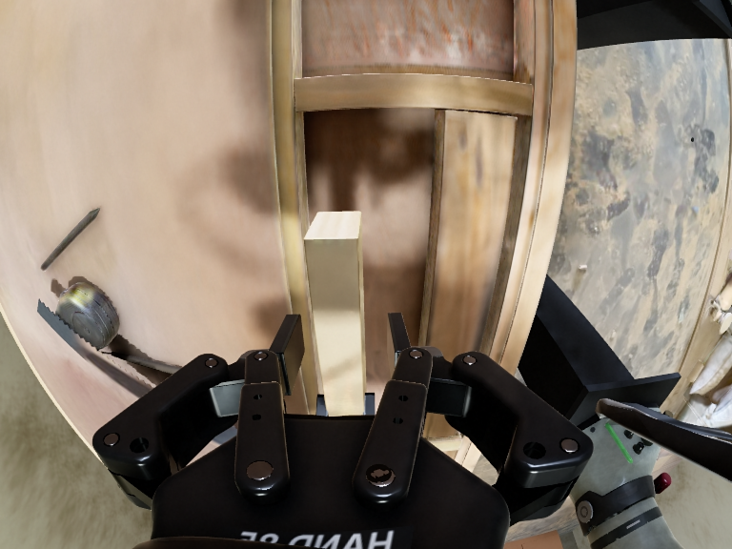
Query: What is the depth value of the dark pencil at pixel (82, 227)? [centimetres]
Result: around 21.7 cm
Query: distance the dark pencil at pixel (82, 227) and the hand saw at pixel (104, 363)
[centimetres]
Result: around 13.8 cm
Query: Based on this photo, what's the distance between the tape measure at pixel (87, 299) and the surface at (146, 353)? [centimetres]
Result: around 8.6 cm
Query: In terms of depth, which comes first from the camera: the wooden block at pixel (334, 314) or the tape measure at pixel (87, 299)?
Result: the wooden block
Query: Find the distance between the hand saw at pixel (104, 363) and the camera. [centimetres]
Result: around 25.7 cm
